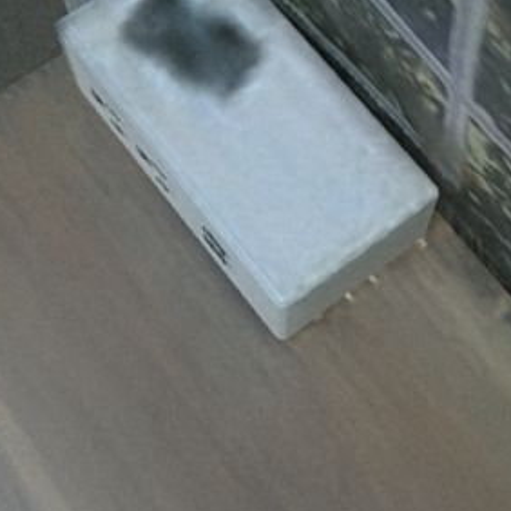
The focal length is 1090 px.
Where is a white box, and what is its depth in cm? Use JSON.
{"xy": [274, 211], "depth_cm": 37.6}
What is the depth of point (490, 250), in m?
0.438
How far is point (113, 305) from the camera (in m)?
0.412
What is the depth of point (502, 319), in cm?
41.0
